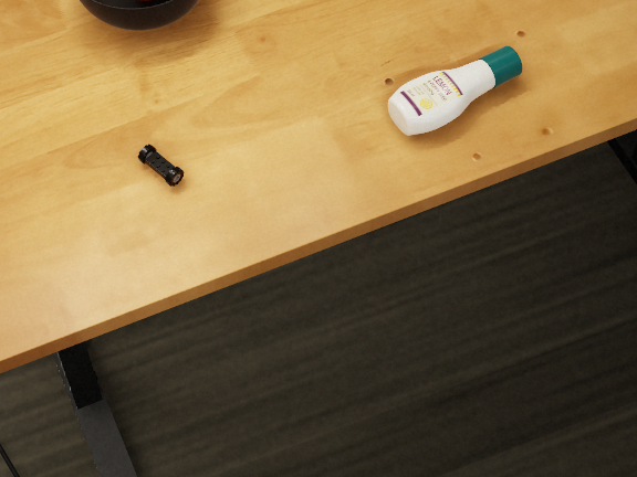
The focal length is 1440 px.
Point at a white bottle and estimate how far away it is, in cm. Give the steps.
Position in the image: (452, 89)
Edge pixels: (392, 120), (491, 70)
Size in the image = sqrt((491 - 392)^2 + (120 - 70)^2) = 111 px
Real size: about 11.7 cm
Distance = focal length * real size / size in the image = 1440 * 11.7 / 111 = 151.8 cm
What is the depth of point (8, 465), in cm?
214.7
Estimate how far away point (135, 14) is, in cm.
156.6
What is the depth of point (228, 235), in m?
1.48
